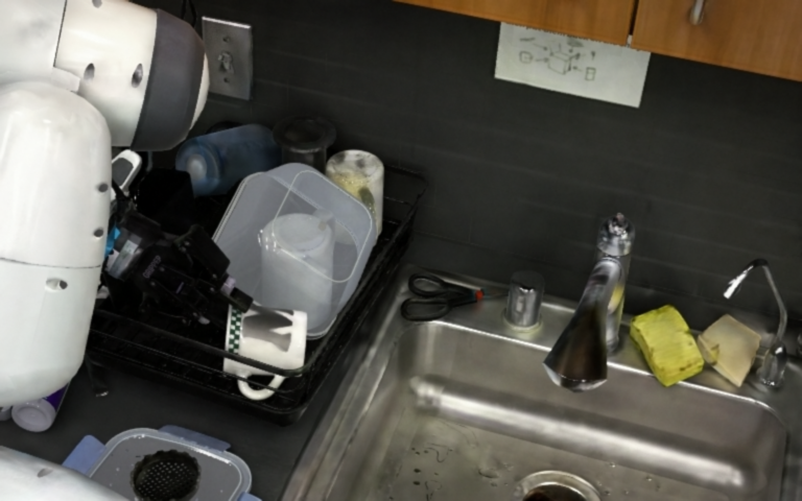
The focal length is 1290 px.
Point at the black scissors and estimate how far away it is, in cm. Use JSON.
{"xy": [432, 295], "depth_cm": 162.9}
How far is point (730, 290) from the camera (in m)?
1.357
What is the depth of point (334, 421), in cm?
146.1
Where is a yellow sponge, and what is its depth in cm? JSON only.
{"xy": [662, 336], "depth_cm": 155.4}
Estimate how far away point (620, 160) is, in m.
1.573
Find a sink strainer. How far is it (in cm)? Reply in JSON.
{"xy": [193, 479], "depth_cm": 136.4}
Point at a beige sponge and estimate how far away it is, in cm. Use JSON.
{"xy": [721, 347], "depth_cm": 156.8}
